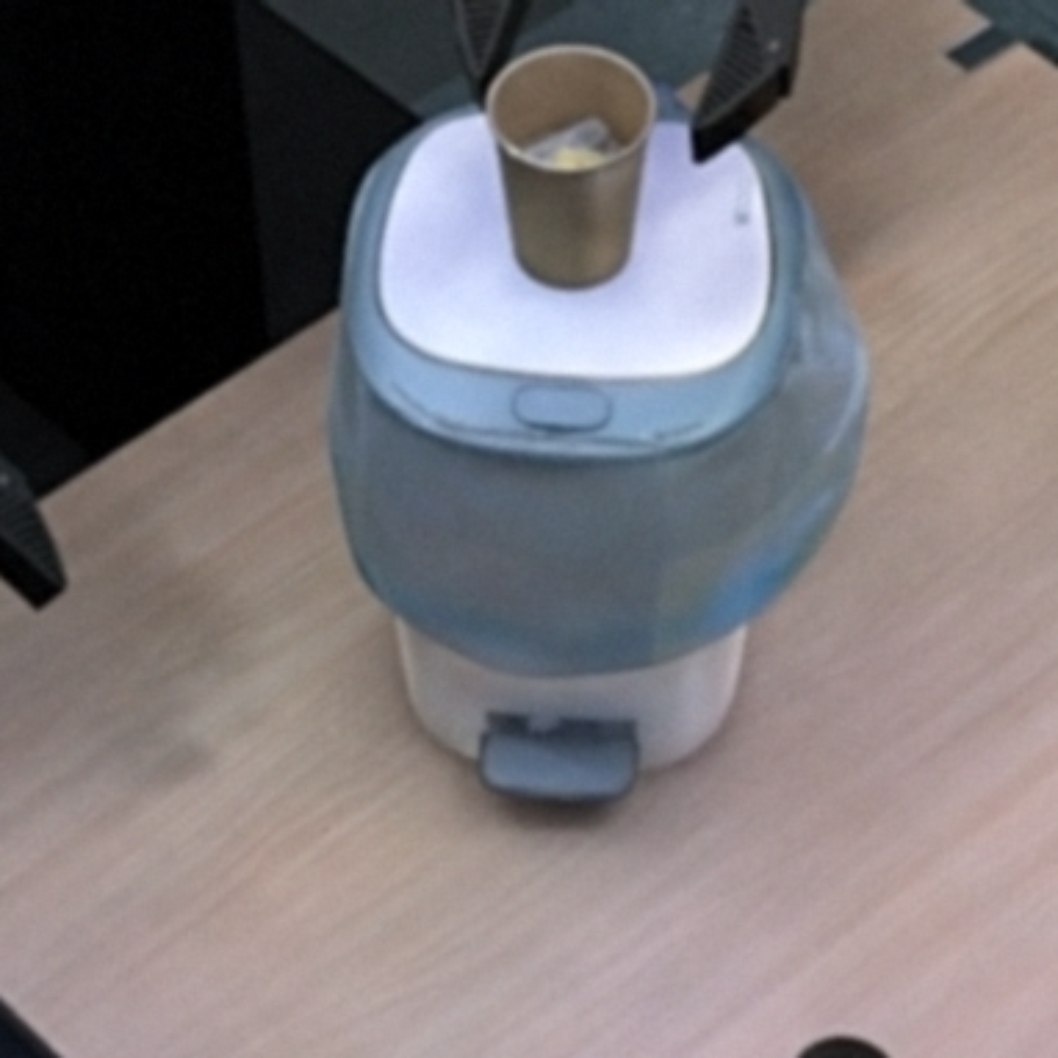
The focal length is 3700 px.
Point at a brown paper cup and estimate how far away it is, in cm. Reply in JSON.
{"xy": [577, 250], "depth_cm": 153.5}
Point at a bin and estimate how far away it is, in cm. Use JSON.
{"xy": [516, 558], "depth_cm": 157.1}
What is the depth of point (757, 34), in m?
1.524
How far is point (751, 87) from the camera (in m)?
1.514
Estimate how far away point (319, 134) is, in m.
2.490
